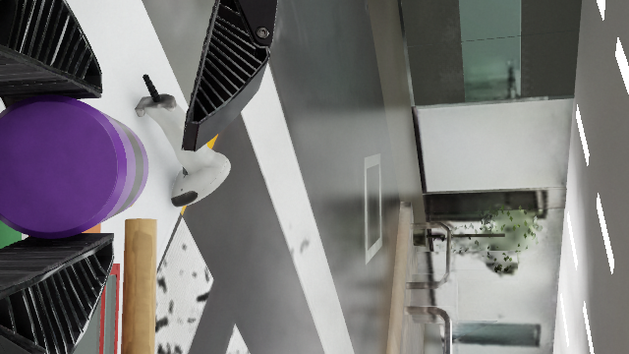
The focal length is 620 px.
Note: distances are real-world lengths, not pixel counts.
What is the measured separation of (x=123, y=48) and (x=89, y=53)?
2.014 feet

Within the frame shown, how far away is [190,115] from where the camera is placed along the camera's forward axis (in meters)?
0.228

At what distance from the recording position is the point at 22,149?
6.65 inches

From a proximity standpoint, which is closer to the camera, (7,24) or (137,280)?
(7,24)

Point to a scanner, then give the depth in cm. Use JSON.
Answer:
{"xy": [208, 165], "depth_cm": 82.2}

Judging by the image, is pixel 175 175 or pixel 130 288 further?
pixel 175 175

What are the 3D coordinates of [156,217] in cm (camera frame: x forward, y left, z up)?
(81.7, 20.7, -5.4)

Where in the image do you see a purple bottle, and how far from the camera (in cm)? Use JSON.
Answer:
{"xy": [80, 163], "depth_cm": 17.2}

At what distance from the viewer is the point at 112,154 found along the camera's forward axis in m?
0.173

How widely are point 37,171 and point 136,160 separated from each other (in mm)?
36

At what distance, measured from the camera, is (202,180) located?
82.1 cm

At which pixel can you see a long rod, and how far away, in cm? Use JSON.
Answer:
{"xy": [143, 258], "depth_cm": 36.6}

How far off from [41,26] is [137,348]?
24.7 centimetres

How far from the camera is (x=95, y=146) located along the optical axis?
0.172m

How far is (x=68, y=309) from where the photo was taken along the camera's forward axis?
162 mm

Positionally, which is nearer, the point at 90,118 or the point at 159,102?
the point at 90,118

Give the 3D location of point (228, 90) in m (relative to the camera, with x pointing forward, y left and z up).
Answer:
(0.242, 0.033, 0.033)

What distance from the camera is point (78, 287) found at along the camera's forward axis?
0.166 metres

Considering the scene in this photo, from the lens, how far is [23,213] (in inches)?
6.66
